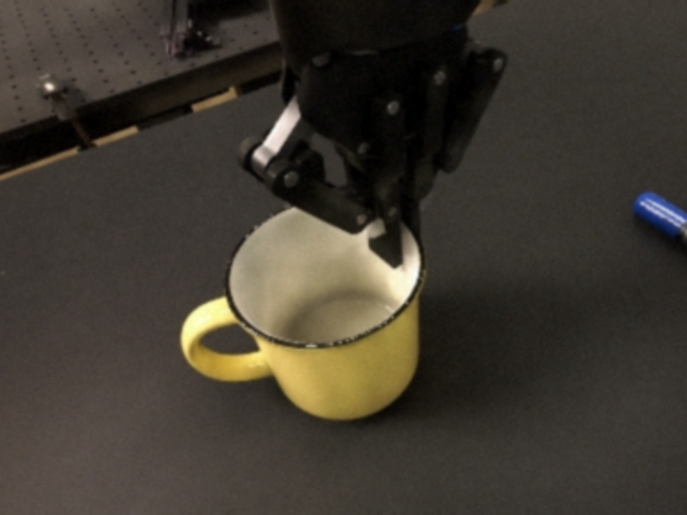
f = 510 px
quick check: point (544, 16) or the yellow cup at (342, 310) closer to cam? Answer: the yellow cup at (342, 310)
How far off is point (473, 388) from whoever took this picture in cm? Answer: around 28.2 centimeters
For point (6, 210) and point (135, 93), which is farther from the camera? Answer: point (135, 93)
Depth-wise, point (394, 213) or point (569, 131): which comes first? Answer: point (394, 213)
Report the depth value at point (13, 16). Report lengths in cm. Answer: around 76.1 centimeters
what is distance between point (544, 16) and the yellow cup at (342, 310)
Report lengths in cm. Answer: around 47.7 centimeters
what is distance between point (569, 131) and point (394, 213)
Report lengths in cm. Answer: around 27.8 centimeters
